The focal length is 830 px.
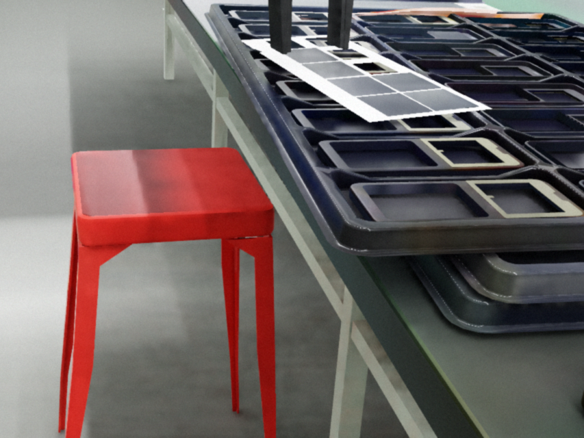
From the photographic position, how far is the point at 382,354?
1360 millimetres

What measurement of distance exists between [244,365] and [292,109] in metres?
1.399

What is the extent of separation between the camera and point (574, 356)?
13.28 inches

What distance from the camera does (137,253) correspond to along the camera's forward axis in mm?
2324

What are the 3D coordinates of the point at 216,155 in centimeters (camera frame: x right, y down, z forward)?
(-12.5, -10.6, 137.5)

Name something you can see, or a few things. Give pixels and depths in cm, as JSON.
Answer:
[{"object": "red stool", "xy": [195, 180], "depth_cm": 126.6}]

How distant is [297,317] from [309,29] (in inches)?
54.70

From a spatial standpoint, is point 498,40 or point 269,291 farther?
point 269,291

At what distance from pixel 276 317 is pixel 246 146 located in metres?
0.494

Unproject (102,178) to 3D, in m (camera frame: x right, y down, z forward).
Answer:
(-0.286, -0.060, 1.247)

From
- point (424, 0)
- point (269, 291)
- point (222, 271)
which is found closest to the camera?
point (424, 0)

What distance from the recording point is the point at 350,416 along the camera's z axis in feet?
5.052

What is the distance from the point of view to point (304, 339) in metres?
1.972

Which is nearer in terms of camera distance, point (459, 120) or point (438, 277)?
point (438, 277)

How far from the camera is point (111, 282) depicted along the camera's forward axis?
85.19 inches

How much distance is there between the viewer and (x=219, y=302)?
2.106 meters

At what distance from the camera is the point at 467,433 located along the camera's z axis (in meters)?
0.297

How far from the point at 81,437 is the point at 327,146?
1311 millimetres
